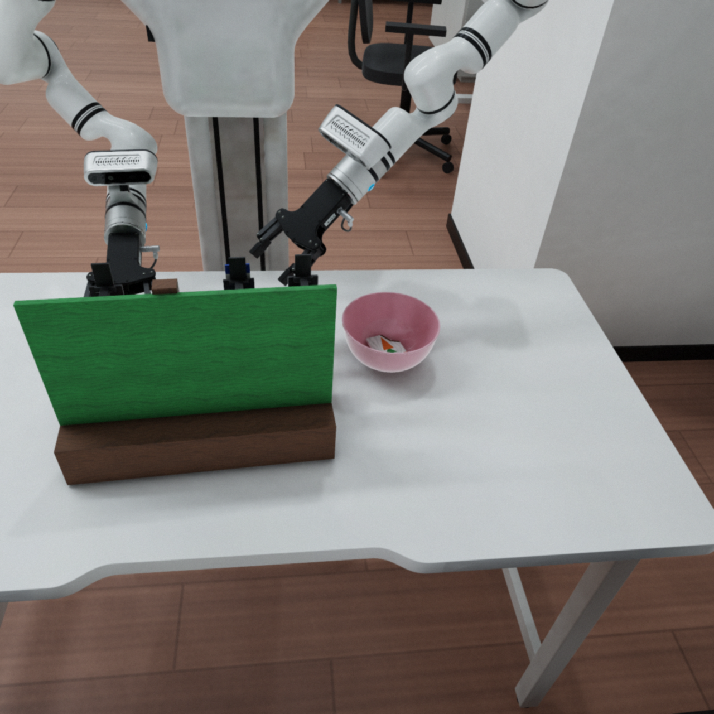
Does the pink bowl seen at (398, 322) appear closer to the camera than the rack seen at (239, 408) in this picture?
no
Please report the distance between the lens and point (33, 387). Measure in centimeters. A rough figure will do. Write numbers in words.
eighty-nine centimetres
How far is it from the pink bowl seen at (398, 322) over to the rack seen at (239, 408) (centimeters)? A rough figure will do. Write numbers in words.
thirty-three centimetres
Between point (325, 681) and point (367, 259), which is nearer the lens?
point (325, 681)
Tell me how far it is between point (464, 425) and point (427, 472). Measure in centimeters. A rough figure will do. Write numbers in words.
eleven centimetres
What's the distance from my viewpoint to point (427, 472) (centimeters)? A rough figure will do. Write numbers in words.
eighty-two centimetres
